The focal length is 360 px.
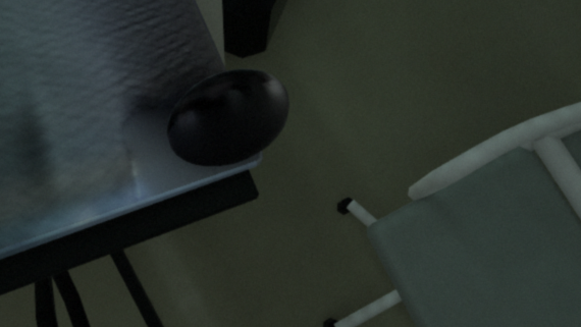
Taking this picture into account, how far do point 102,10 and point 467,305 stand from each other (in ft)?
2.42

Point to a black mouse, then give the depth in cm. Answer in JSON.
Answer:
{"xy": [242, 121], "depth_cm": 25.4}

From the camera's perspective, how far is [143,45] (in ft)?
0.97

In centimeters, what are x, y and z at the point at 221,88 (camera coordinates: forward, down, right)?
(25.7, -5.3, -4.8)

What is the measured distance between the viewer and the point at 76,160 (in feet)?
0.84

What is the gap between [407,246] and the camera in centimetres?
69.9

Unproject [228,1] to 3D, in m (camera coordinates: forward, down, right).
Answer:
(1.064, -0.470, -0.178)

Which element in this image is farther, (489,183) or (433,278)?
(489,183)

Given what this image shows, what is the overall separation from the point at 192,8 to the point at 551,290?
2.730ft

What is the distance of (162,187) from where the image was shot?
0.26 m

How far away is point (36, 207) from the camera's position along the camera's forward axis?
0.789 ft

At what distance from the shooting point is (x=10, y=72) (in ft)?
0.88

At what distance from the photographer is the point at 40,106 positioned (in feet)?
0.86

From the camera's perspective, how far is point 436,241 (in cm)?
71.0

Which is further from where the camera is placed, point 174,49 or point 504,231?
point 504,231

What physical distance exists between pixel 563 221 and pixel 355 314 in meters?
0.56

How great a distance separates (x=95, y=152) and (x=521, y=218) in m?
0.81

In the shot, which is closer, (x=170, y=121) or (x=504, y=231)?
(x=170, y=121)
